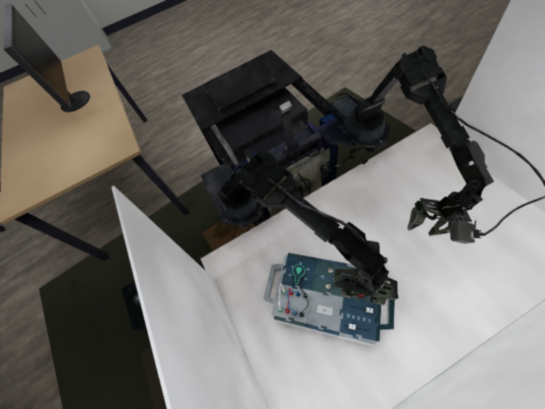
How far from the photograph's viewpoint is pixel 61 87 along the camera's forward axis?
1.572 metres

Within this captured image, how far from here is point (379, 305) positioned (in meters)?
0.814

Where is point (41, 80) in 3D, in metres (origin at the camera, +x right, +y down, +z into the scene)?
(-1.189, -0.637, 1.391)

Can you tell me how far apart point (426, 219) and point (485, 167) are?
0.405m

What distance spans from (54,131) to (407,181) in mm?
2013

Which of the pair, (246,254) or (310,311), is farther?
(246,254)

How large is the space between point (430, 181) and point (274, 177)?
0.774m

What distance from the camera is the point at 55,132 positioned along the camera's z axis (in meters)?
1.666

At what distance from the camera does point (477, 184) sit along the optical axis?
0.636 meters

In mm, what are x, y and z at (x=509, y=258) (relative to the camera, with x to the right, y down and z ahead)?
(792, 181, 902)

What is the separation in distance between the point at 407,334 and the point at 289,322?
0.372 metres

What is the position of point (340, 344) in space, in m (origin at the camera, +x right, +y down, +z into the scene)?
(0.215, 0.442, 0.857)

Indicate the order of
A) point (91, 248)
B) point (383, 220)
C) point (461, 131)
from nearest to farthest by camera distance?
point (461, 131)
point (383, 220)
point (91, 248)

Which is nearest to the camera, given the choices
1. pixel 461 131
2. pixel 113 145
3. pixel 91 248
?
pixel 461 131

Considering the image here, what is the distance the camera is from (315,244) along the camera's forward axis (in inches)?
40.73

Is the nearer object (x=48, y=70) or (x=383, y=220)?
(x=383, y=220)

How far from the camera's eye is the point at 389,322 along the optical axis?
30.98 inches

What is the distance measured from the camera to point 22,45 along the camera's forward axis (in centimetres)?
137.8

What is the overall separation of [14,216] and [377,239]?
1751mm

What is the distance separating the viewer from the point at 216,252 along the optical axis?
3.557ft

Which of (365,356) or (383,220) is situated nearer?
(365,356)

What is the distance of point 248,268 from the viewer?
1029 millimetres

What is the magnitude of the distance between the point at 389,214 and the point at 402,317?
370 millimetres
